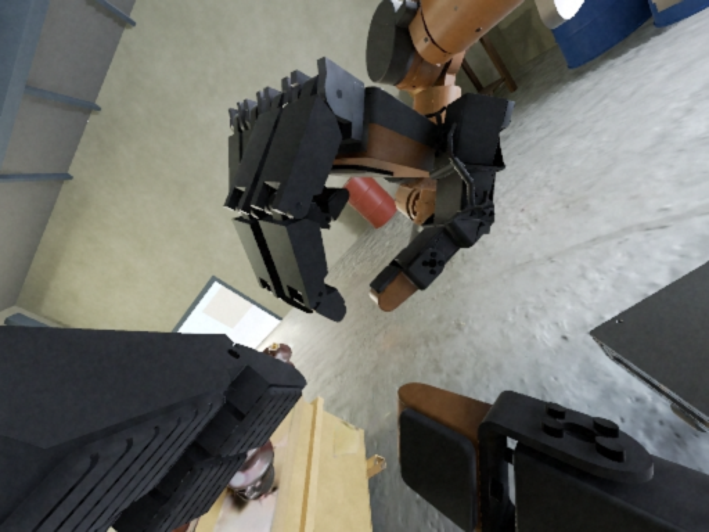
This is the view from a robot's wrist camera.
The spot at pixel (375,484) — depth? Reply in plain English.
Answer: The spot at pixel (375,484) appears at a camera distance of 1099 mm.
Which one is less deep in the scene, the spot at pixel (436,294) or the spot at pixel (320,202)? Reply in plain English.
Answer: Of the spot at pixel (436,294) and the spot at pixel (320,202), the shallower in depth is the spot at pixel (320,202).
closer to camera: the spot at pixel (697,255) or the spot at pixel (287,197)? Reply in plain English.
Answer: Between the spot at pixel (697,255) and the spot at pixel (287,197), the one closer to the camera is the spot at pixel (287,197).
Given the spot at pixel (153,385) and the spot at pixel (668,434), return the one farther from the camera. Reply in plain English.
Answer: Between the spot at pixel (153,385) and the spot at pixel (668,434), the one lying at greater depth is the spot at pixel (668,434).
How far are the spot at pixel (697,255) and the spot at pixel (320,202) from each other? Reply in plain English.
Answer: As the crow flies, the spot at pixel (697,255) to the spot at pixel (320,202) is 1340 mm.
